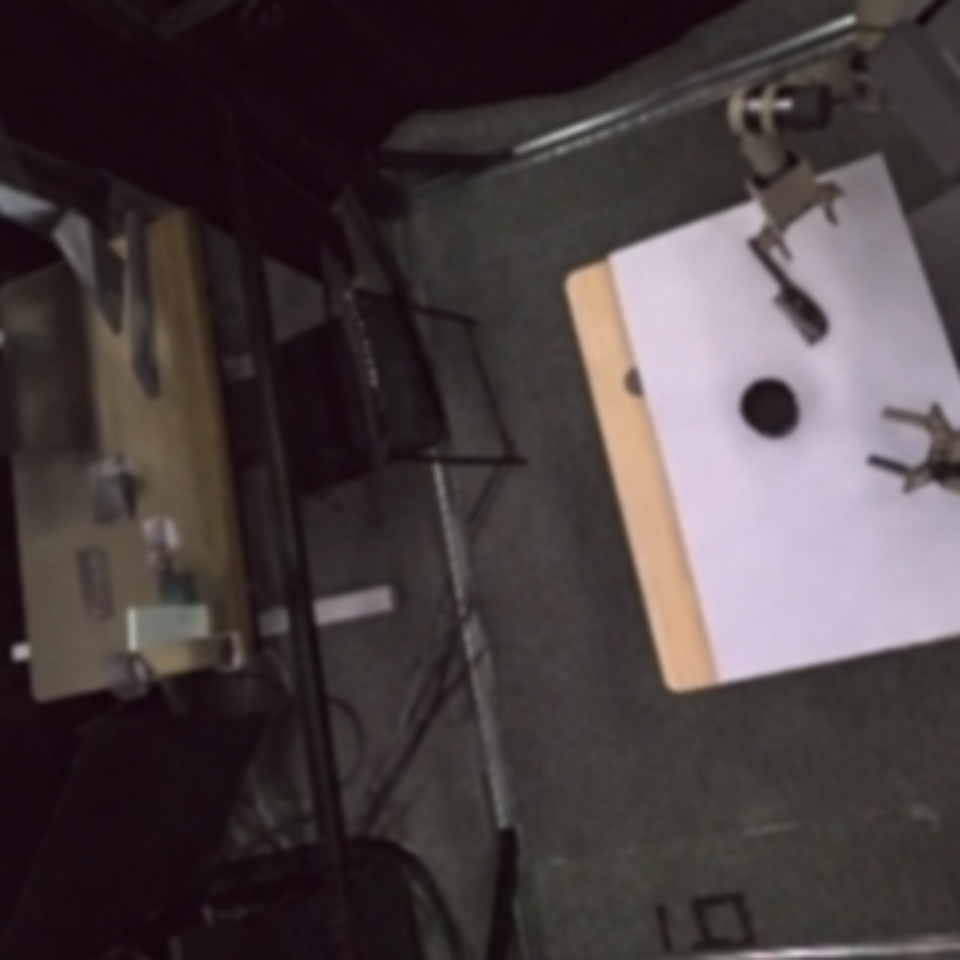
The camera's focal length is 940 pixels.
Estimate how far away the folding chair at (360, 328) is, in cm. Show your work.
Physical span: about 50.6 cm
Opposite edges: (329, 238), (406, 462)
Span in pixels = sqrt((406 - 329)^2 + (462 - 238)^2) = 237 px
Distance from the camera = focal length * physical span / span in pixels = 940 * 50.6 / 237 = 200.7 cm
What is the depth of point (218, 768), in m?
2.444
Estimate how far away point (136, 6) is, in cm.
170.7
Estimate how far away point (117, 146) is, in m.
1.876
